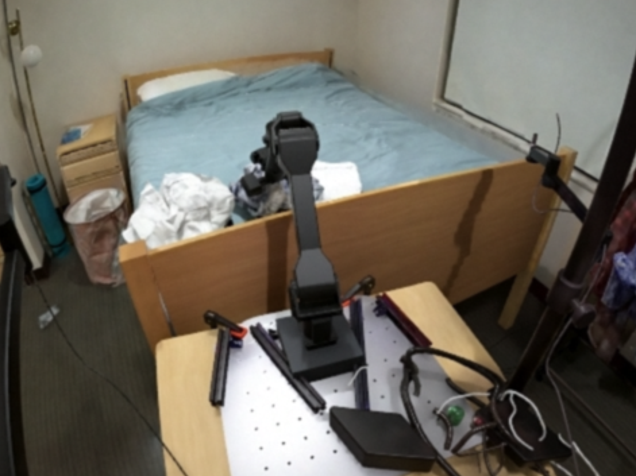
Between the power brick at (354, 429) and the spot at pixel (430, 376), the one lying at greater depth is the spot at pixel (430, 376).
The estimated depth of the nightstand at (74, 161) from the camera is 2.05 m.
Taking depth into account, the power brick at (354, 429) and the nightstand at (74, 161) are 2.24 m apart.
In camera coordinates, the spot at pixel (527, 166) has a depth of 1.24 m.
